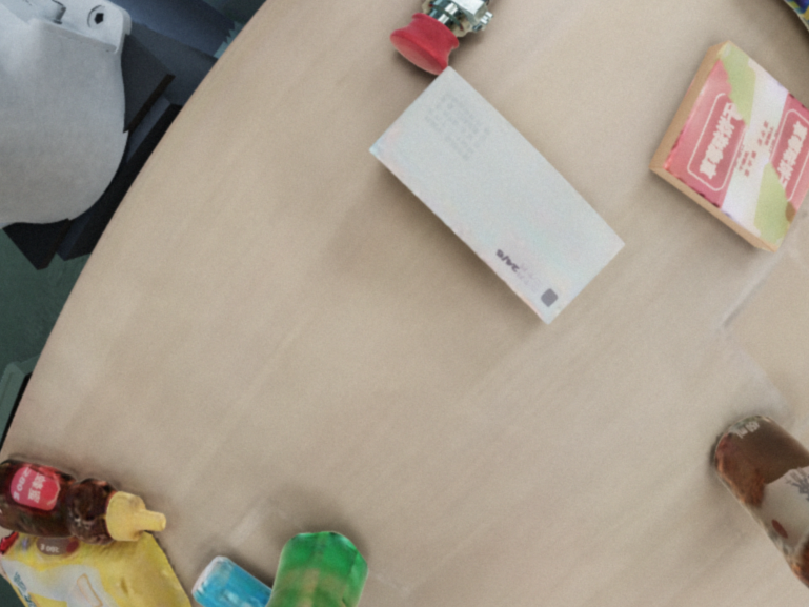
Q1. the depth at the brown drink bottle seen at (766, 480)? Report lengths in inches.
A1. 11.6 in

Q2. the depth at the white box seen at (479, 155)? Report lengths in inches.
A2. 10.3 in

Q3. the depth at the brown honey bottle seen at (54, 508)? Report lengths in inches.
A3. 13.1 in

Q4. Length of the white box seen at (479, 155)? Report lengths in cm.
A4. 12.6 cm

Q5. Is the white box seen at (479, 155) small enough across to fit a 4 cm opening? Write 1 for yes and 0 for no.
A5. 0

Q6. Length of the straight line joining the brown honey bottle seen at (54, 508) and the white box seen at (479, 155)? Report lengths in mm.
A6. 391 mm

